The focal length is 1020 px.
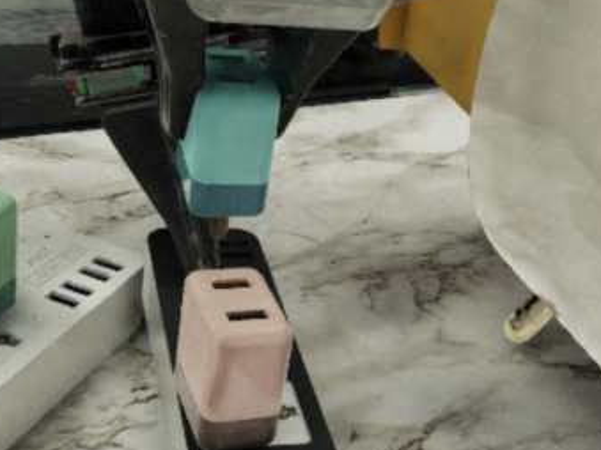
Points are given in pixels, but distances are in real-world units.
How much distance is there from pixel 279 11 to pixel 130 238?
0.314m

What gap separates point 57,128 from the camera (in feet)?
1.970

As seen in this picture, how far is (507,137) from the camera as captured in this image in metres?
0.387

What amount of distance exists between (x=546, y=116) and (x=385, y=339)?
0.141 m

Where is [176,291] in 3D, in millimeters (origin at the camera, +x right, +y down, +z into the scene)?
(-49, 26, 410)

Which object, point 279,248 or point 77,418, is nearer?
point 77,418

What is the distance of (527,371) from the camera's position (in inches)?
17.67

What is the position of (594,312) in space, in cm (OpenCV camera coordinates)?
(10.2, 3.1, 34.8)

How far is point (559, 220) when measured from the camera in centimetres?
35.8

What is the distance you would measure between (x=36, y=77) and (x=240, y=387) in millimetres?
394

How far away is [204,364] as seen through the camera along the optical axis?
31.6 centimetres

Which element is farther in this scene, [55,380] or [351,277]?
[351,277]

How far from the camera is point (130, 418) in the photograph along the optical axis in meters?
0.387

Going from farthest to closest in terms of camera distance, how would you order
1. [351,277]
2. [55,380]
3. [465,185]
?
[465,185] > [351,277] > [55,380]

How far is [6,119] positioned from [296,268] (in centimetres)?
20.6

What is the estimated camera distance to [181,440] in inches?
13.52

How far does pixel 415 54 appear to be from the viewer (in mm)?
504
